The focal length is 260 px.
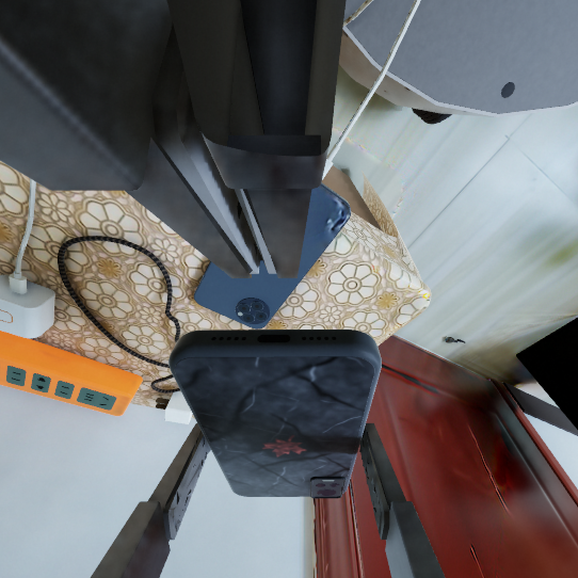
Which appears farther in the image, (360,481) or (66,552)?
(360,481)

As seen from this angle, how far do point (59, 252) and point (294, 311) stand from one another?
19.8 cm

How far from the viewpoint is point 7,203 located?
20.2cm

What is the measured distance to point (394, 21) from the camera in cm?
21.9

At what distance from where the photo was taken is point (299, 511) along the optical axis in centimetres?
37.4

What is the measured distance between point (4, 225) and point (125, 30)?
0.283 m

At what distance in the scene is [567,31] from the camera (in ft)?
0.693

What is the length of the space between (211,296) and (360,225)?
0.165 metres

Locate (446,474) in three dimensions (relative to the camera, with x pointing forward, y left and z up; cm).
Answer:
(54.5, -35.5, -41.1)

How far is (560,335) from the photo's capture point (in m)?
0.843

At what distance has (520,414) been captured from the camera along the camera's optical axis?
0.921 meters

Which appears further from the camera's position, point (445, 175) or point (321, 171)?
point (445, 175)

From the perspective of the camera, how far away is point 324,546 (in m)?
0.345

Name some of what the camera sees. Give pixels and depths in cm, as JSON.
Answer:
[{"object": "black phone", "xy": [258, 432], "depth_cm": 11.5}, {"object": "black braided cable", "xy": [65, 277], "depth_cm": 23.6}, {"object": "white charger", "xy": [32, 309], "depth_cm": 22.9}]

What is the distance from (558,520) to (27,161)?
110.8 centimetres

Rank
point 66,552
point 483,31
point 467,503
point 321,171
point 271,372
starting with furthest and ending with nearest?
1. point 467,503
2. point 66,552
3. point 483,31
4. point 271,372
5. point 321,171

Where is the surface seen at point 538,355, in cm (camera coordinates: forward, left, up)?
(87.8, -92.8, -24.6)

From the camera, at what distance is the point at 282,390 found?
0.311 ft
